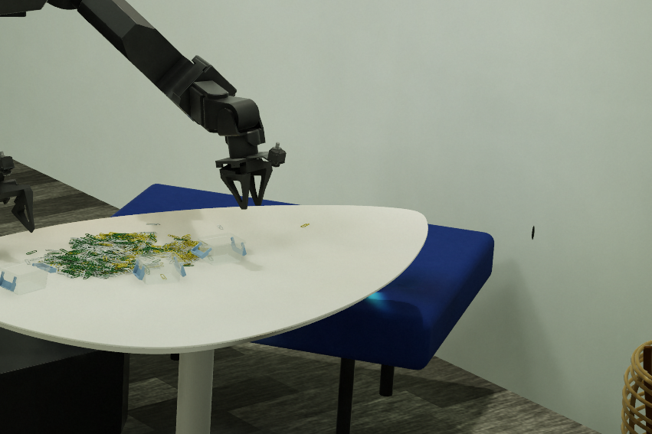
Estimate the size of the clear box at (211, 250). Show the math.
Real size ~ 10.2 cm
Edges: (192, 253), (244, 245)
Size in pixels = sqrt((244 - 192)**2 + (253 - 245)**2) = 53 px
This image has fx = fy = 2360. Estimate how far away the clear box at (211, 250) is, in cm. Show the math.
Depth = focal length * real size / size in pixels = 2360 * 10.2 / 53 = 454.2 cm
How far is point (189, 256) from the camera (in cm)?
453.9
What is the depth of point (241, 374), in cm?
558.3
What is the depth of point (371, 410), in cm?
541.7
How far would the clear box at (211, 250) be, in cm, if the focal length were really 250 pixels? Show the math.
Depth = focal length * real size / size in pixels = 250 * 10.2 / 53 = 48.1 cm
